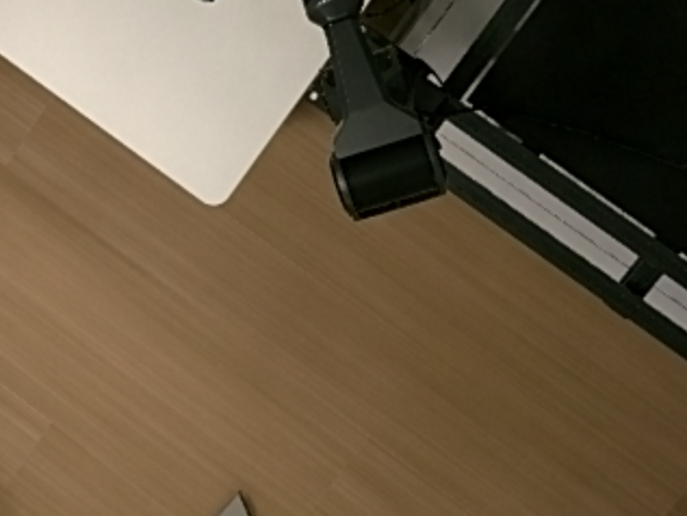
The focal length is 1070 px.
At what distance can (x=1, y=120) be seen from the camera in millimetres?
2143

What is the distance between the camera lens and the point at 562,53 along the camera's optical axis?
4.612 ft

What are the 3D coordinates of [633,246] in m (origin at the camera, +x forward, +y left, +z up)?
(1.423, -0.359, 0.021)

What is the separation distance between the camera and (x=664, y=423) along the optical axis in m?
2.23

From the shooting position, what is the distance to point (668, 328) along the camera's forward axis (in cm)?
144.0

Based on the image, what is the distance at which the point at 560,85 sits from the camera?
1.41 meters

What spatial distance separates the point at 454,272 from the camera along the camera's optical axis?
2.18 m

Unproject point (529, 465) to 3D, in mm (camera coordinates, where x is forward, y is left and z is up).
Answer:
(2245, -356, -401)

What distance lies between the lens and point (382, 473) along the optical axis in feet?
7.40

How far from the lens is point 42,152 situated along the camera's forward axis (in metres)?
2.15

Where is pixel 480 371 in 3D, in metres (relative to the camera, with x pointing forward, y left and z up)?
(2.215, -0.260, -0.218)

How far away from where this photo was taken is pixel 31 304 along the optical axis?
2209 millimetres
